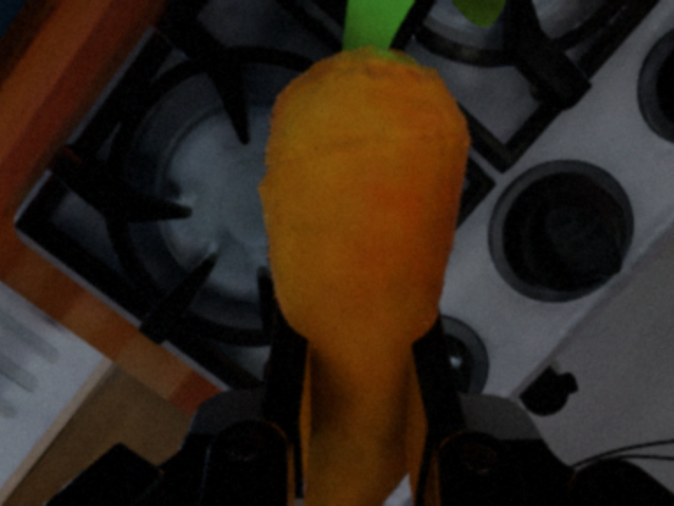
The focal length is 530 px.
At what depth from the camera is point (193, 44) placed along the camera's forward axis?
18.4cm

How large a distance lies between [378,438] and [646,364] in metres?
0.900

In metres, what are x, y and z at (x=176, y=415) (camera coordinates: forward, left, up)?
(0.351, 0.106, -0.107)

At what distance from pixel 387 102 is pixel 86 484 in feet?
0.244

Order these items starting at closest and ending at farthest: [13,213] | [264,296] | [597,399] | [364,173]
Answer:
1. [364,173]
2. [264,296]
3. [13,213]
4. [597,399]

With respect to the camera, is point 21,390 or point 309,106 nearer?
point 309,106

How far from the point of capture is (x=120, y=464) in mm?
77

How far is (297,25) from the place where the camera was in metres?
0.200

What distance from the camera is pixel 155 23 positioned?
0.184m

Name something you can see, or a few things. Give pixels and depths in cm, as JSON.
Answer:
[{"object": "carrot", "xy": [372, 115], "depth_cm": 9.0}]

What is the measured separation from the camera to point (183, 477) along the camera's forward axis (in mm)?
79

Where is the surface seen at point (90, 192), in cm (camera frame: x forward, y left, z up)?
(19.4, 9.0, 2.2)

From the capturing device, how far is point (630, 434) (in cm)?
87.2

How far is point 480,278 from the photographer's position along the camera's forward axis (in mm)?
226

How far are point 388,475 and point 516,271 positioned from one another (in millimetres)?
132

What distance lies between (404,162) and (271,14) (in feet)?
0.461

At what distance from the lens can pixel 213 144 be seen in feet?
0.673

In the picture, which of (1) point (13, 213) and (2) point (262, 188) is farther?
(1) point (13, 213)
